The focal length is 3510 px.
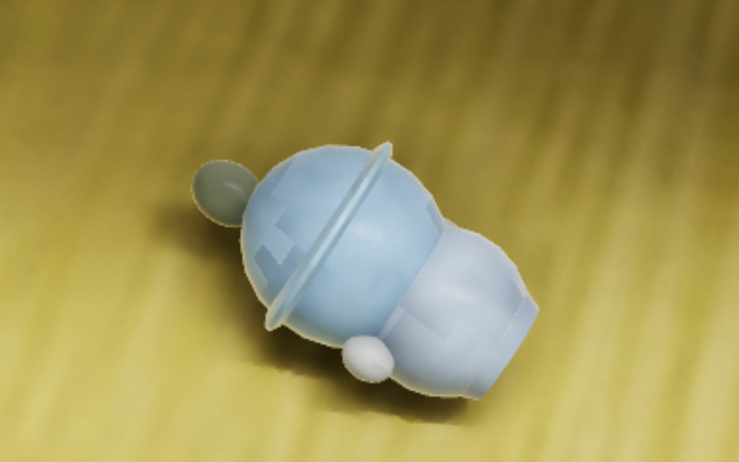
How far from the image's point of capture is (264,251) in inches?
13.83

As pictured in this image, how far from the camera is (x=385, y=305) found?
35.1cm

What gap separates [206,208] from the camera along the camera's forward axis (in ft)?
1.176

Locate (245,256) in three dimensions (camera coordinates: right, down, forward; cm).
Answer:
(-1.3, 0.3, 35.5)

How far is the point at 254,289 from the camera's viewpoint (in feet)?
1.170

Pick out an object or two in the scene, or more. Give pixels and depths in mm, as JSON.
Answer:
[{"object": "small light blue figurine", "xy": [374, 235], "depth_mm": 349}]

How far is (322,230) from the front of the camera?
0.349m

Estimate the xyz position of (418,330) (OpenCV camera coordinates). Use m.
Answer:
(0.005, 0.010, 0.350)

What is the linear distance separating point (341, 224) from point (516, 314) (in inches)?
0.82

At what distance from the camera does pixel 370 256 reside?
349mm

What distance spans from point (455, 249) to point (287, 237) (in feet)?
0.056

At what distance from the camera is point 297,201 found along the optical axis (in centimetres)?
35.0

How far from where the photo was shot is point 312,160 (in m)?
0.354

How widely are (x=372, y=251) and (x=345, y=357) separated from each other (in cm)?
1.2

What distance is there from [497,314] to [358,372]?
0.049 ft
